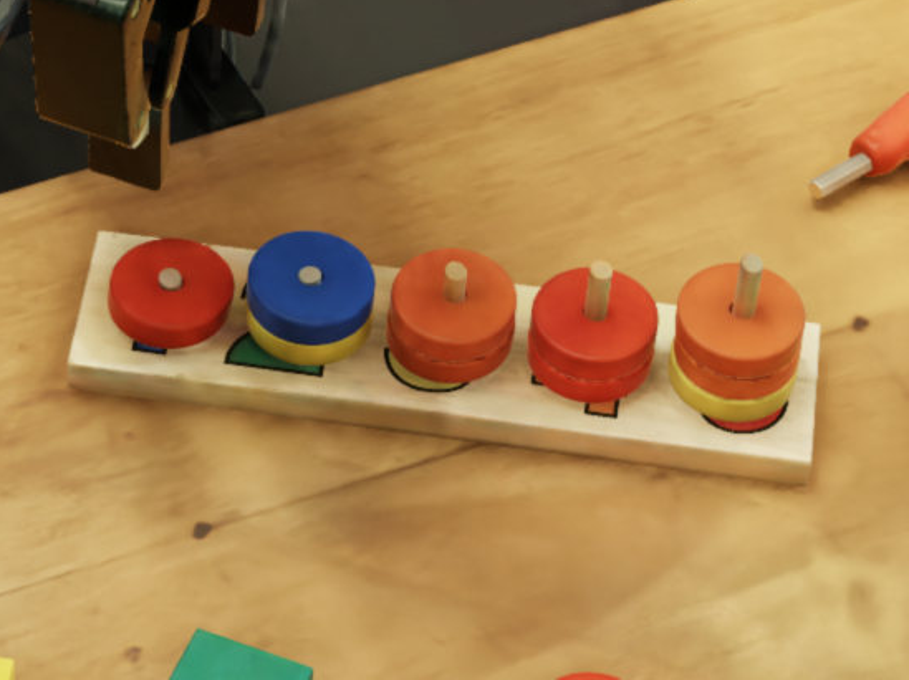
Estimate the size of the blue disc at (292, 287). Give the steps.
Real size ~ 3.7 cm
Edge pixels: (246, 287), (375, 287)
Size in the image = 375 - 246 = 129 px
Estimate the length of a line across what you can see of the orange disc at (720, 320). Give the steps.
Real size ~ 3.6 cm
Edge pixels: (675, 320), (804, 320)
Size in the image = 804 - 675 = 129 px
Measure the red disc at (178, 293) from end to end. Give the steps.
Real size ~ 3.6 cm
Edge pixels: (107, 293), (233, 293)
Size in the image = 233 - 107 = 126 px
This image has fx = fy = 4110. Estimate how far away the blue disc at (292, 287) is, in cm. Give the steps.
Depth = focal length * real size / size in the image = 4110 * 3.7 / 129 = 117.9 cm
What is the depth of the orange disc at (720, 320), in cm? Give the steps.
Depth = focal length * real size / size in the image = 4110 * 3.6 / 129 = 114.7 cm
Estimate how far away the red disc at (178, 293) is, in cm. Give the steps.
Depth = focal length * real size / size in the image = 4110 * 3.6 / 126 = 117.4 cm
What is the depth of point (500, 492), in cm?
116.9
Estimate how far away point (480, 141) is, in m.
1.26
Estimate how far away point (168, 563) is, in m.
1.15
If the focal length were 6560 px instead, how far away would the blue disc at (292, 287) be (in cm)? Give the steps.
Depth = focal length * real size / size in the image = 6560 * 3.7 / 129 = 188.2 cm
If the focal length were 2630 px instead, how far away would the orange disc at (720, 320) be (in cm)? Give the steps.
Depth = focal length * real size / size in the image = 2630 * 3.6 / 129 = 73.4 cm
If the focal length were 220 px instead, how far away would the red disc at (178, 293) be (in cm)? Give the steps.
Depth = focal length * real size / size in the image = 220 * 3.6 / 126 = 6.3 cm
